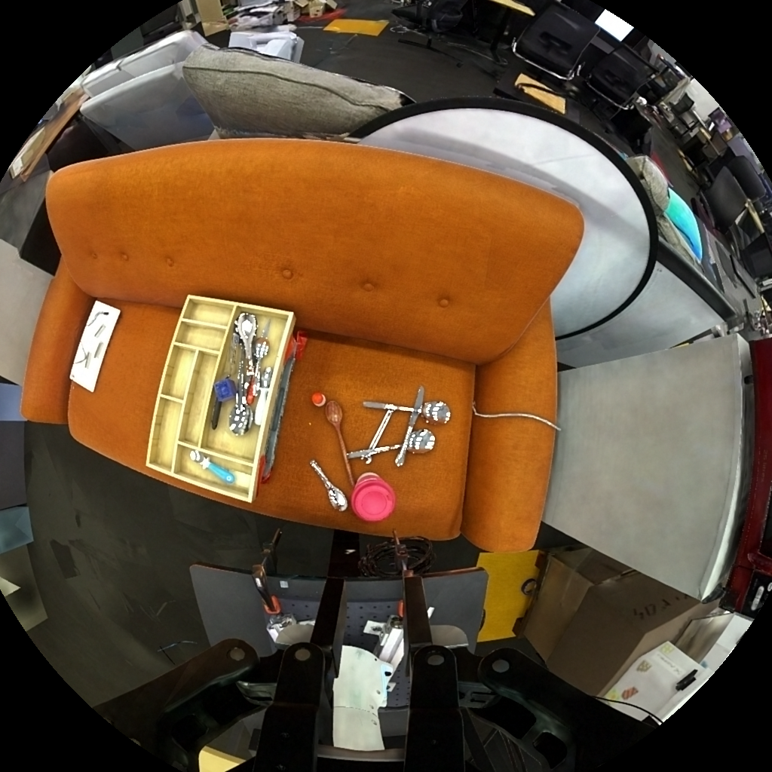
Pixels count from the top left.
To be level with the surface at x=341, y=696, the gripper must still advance 156 millimetres.
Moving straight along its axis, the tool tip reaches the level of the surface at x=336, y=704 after 138 millimetres.
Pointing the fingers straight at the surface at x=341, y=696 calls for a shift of 64 millimetres to the left and 394 millimetres down.
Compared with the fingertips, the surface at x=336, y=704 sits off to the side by 69 millimetres to the left.
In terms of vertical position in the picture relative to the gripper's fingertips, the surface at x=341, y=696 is further down.
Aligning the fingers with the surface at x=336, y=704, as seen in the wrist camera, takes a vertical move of 392 millimetres down.
